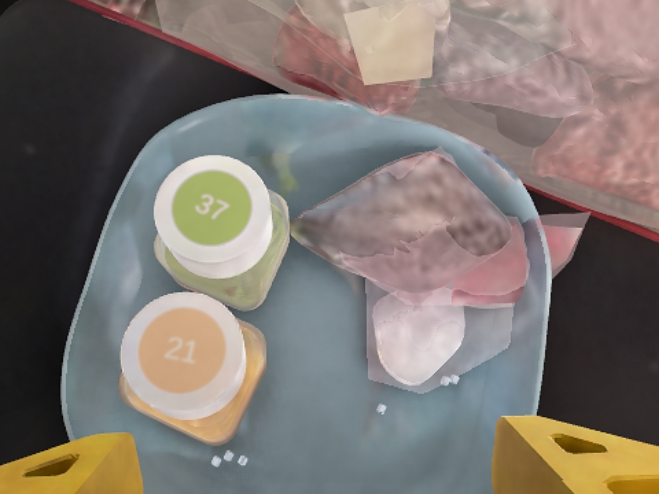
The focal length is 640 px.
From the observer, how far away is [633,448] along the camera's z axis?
0.258 ft

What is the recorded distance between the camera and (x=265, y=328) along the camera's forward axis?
0.208 m

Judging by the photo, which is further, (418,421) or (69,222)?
(69,222)

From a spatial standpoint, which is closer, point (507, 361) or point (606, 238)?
point (507, 361)

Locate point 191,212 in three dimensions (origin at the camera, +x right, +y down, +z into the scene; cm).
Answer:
(-3.4, -0.9, 16.0)

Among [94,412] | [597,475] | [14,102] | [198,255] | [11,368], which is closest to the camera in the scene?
[597,475]

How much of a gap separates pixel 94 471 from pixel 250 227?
0.088 metres

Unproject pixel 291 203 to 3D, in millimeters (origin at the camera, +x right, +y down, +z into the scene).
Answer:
(-13, -15, 222)

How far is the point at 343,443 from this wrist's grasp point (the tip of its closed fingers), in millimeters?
107

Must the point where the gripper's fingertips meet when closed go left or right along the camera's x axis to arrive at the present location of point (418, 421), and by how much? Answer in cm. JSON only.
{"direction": "right", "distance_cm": 3.0}

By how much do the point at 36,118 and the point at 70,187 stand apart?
0.032m

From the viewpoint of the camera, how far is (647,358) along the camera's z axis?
0.692 feet

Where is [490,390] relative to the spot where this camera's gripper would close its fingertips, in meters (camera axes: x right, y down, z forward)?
(0.051, 0.013, 0.099)

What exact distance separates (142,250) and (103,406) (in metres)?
0.049

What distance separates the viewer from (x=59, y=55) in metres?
0.242

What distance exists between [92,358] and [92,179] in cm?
7.1

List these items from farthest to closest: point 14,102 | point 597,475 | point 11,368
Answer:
point 14,102 → point 11,368 → point 597,475

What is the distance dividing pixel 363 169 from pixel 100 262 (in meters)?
0.091

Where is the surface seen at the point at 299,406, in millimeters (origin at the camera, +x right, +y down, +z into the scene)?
(-9, 50, 200)

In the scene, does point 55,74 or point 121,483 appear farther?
point 55,74

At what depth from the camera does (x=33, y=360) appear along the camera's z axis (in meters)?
0.206

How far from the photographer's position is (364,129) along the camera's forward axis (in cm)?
21.2

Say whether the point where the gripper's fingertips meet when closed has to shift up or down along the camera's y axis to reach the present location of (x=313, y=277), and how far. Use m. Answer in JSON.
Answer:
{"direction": "up", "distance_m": 0.020}

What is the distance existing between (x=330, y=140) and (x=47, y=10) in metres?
0.128

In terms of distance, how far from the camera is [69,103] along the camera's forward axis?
0.236m

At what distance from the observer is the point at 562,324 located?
0.214 meters

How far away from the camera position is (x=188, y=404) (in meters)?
0.144
